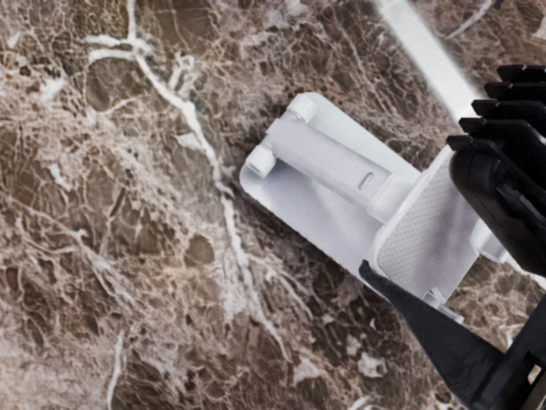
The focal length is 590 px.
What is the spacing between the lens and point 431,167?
0.768 feet

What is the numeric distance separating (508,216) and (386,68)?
0.218 metres

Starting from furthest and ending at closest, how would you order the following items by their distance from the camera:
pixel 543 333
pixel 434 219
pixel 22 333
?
pixel 22 333
pixel 434 219
pixel 543 333

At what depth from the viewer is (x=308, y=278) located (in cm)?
32.1

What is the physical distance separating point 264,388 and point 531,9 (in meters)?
0.270

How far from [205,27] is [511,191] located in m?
0.238

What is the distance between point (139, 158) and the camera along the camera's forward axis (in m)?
0.317

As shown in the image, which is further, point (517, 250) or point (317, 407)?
point (317, 407)

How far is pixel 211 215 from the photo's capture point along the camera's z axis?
1.044 feet

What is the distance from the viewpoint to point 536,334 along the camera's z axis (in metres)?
0.174

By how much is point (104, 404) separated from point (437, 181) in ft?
0.656

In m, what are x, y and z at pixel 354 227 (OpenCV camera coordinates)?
(0.042, 0.012, 0.307)

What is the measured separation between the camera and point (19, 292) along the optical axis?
30.5 cm

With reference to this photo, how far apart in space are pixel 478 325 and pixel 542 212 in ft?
0.714

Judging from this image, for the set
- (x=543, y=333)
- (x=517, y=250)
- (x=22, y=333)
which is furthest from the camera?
(x=22, y=333)

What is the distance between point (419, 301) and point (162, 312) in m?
0.152

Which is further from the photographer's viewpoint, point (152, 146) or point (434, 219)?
point (152, 146)

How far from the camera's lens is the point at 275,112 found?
32.6 cm

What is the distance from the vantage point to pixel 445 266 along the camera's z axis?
0.925ft

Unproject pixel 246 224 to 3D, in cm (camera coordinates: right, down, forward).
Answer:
(-1.4, 1.0, 32.0)

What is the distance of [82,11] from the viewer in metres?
0.320

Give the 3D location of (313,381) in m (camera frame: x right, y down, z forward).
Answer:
(0.022, 0.095, 0.317)
